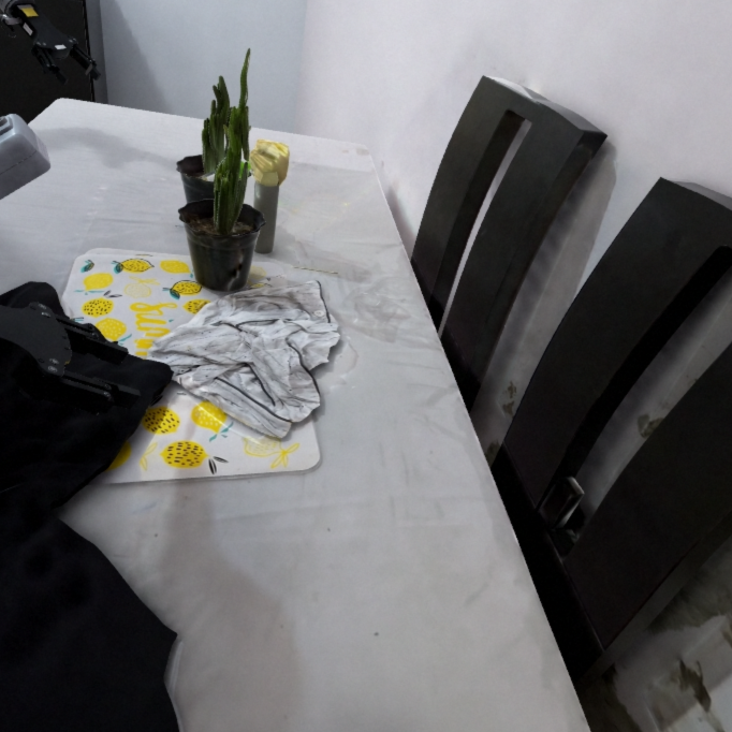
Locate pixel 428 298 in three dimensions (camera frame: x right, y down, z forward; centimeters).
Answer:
(12.1, -13.0, 107.7)

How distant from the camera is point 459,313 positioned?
3.181ft

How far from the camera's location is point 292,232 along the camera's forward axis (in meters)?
1.025

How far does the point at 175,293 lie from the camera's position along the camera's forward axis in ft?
2.625

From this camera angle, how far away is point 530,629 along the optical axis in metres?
0.504

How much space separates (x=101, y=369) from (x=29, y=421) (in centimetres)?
9.2

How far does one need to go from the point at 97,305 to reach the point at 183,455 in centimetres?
29.1

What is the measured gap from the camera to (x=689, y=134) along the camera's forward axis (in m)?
0.636

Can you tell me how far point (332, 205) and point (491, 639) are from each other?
2.917 ft

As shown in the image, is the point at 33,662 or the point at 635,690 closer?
the point at 33,662

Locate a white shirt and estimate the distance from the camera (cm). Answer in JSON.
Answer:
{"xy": [250, 359], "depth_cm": 70.7}

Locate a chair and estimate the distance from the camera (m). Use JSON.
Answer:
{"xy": [658, 274], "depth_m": 0.601}

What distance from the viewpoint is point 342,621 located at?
48.0 centimetres

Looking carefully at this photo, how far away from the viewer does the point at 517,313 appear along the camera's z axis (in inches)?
38.77

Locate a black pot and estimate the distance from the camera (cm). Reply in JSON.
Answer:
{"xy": [222, 268], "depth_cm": 79.1}

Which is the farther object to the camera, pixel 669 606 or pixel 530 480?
pixel 530 480

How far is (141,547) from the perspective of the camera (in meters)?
0.499

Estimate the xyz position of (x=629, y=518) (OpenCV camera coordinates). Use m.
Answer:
(0.292, 0.169, 0.622)

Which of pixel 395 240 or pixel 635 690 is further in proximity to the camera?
pixel 395 240

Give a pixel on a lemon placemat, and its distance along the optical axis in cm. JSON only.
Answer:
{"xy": [185, 439], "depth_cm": 59.7}

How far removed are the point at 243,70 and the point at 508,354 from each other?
2.067 ft
